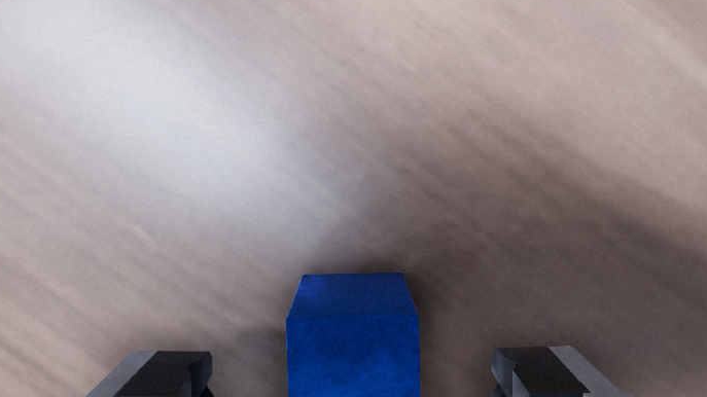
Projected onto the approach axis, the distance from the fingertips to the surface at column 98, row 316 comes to 1.8cm.
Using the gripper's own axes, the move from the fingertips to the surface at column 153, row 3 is 4.8cm left, 8.2cm up and 1.8cm forward.
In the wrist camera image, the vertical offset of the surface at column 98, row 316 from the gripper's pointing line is 0.5cm up.
